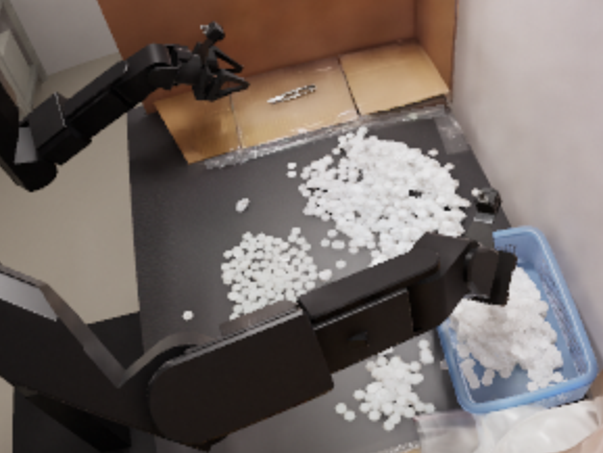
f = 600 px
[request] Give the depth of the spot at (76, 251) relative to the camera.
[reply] roughly 204.2 centimetres
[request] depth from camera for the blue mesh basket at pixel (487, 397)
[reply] roughly 77.4 centimetres
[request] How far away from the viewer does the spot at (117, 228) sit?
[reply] roughly 207.7 centimetres
